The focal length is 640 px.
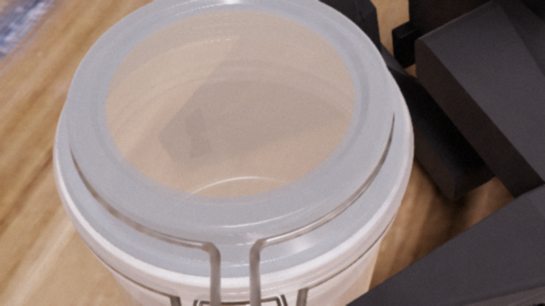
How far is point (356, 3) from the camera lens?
194 millimetres

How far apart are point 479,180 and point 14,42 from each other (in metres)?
0.196

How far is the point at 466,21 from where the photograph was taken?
0.161 m

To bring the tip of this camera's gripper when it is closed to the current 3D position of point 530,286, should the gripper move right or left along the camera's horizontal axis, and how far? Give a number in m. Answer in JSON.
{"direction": "right", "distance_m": 0.055}

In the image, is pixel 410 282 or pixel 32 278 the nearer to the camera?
pixel 410 282

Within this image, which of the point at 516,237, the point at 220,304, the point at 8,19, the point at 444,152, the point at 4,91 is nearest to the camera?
the point at 220,304

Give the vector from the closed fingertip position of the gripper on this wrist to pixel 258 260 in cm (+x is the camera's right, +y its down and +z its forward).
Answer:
(0.0, -1.6, 0.4)

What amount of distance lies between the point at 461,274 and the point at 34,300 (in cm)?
13.4

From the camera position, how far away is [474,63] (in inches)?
6.11

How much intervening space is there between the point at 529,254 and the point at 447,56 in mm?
53

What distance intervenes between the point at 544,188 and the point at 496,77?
3.2cm

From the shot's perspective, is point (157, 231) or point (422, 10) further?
point (422, 10)

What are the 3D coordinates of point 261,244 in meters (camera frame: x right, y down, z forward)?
(-0.002, 0.017, 0.116)

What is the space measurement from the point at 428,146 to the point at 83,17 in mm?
165

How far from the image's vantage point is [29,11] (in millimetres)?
282

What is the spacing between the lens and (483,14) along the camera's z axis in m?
0.161

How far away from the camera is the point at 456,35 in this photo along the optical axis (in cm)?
15.9

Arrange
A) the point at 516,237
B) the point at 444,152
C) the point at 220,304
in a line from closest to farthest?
the point at 220,304, the point at 516,237, the point at 444,152

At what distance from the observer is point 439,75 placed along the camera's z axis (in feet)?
0.530

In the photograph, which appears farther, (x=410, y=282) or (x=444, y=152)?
(x=444, y=152)

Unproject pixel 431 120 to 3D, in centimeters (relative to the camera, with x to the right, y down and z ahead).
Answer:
(5.1, -1.1, 20.4)

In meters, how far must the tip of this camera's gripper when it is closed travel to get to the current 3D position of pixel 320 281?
0.022

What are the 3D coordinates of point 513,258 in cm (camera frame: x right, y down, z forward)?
(5.0, 2.2, 13.2)

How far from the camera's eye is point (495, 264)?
5.25 inches

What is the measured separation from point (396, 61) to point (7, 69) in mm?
157

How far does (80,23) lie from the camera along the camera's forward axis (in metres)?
0.277
